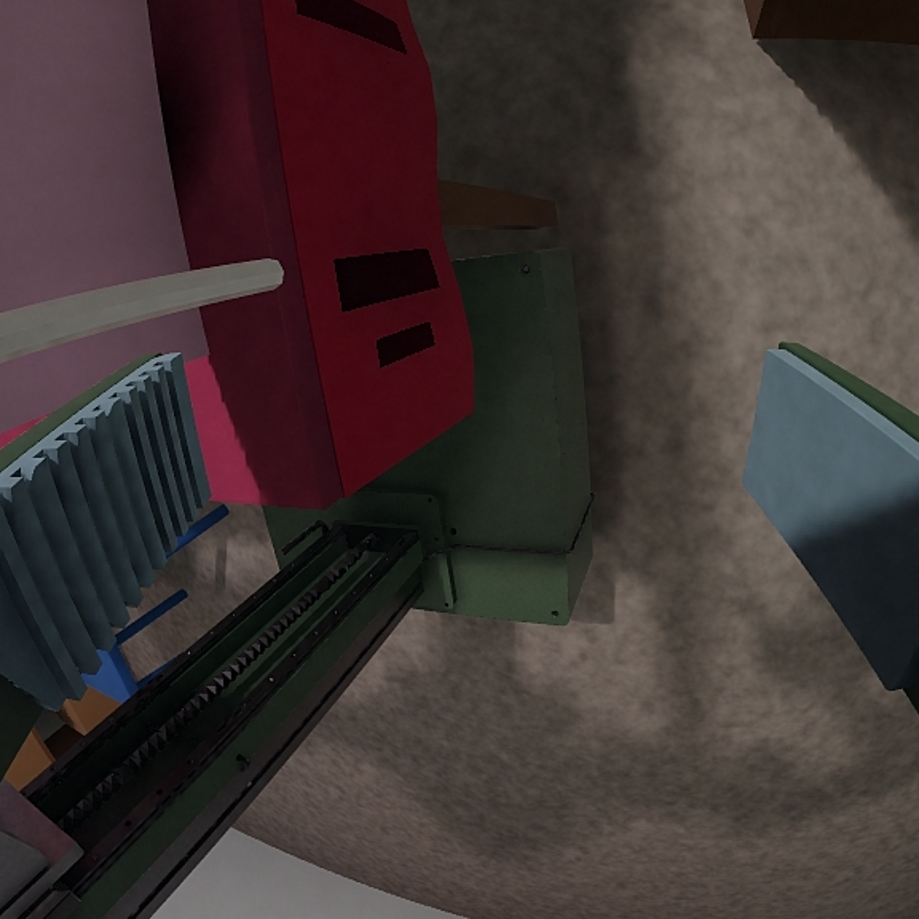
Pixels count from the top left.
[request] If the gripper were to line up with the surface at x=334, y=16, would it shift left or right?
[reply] left
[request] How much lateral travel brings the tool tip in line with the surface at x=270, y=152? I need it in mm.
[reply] 74 left
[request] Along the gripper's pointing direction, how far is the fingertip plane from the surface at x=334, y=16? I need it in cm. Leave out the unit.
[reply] 21.3
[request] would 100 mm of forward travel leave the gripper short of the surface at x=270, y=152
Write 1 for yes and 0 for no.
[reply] 1
